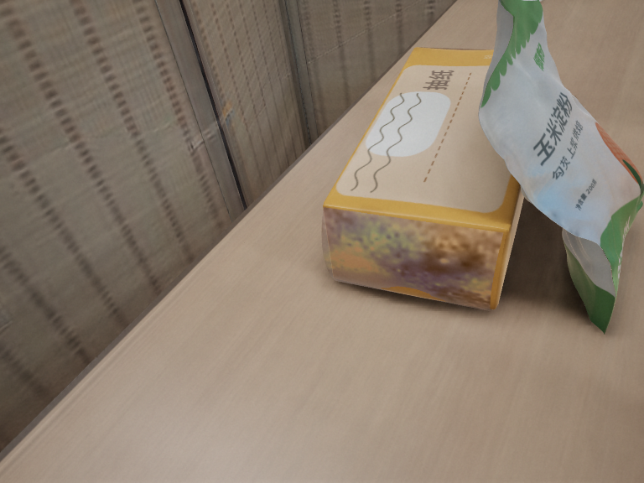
Need depth of the yellow tissue pack located at <445, 188> from the camera. Use mm.
Answer: 314
Measure how far pixel <273, 450> and the yellow tissue pack located at <445, 188> are from each other. Use mm.
Answer: 190
Can you tell me which is farther away, pixel <49, 381> or pixel <611, 269>?
Answer: pixel <49, 381>
distance from camera to pixel <109, 352> (mm)?
Answer: 349
How far from pixel <388, 24> is pixel <611, 269> (mm)?
Answer: 875
